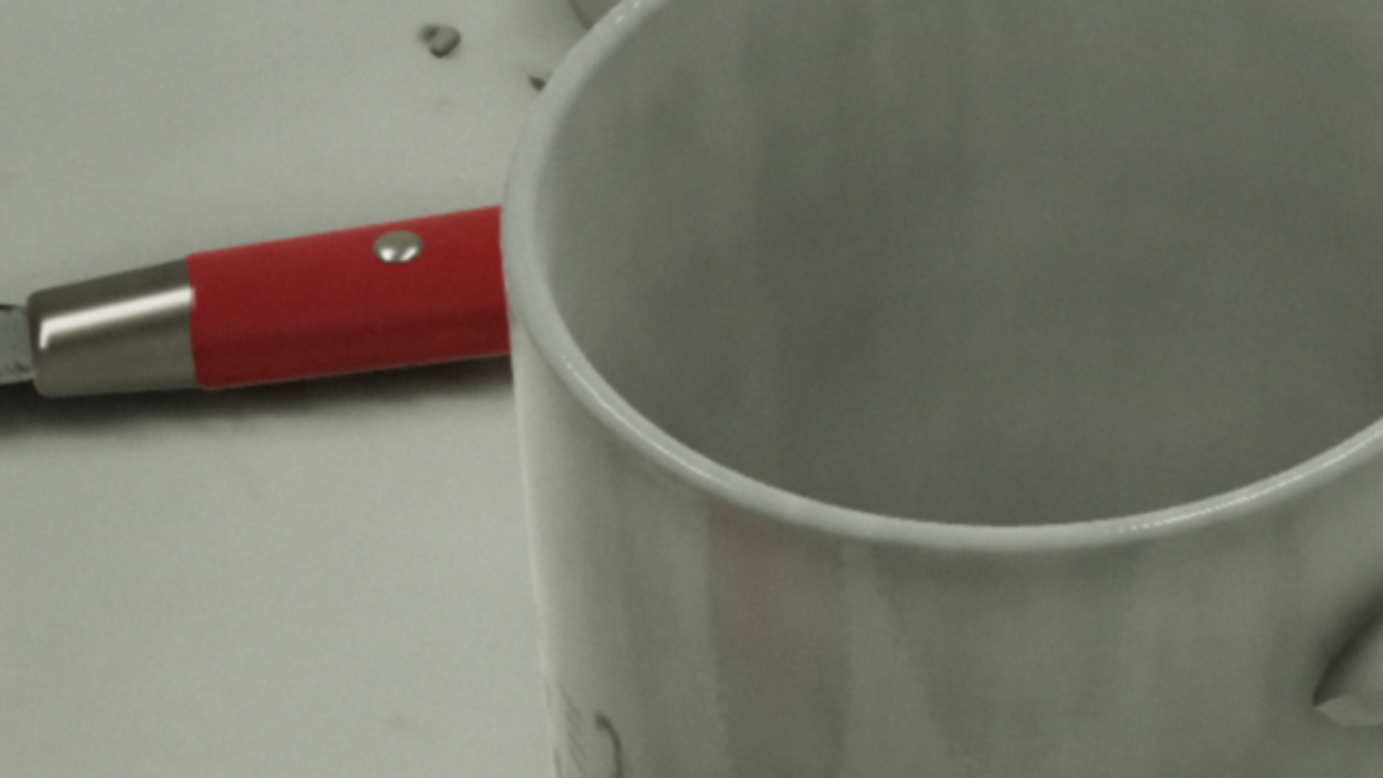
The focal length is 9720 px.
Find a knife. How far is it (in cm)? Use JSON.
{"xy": [395, 315], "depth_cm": 87.0}
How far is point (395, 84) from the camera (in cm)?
90.8
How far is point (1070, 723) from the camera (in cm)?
72.7
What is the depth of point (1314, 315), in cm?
79.6
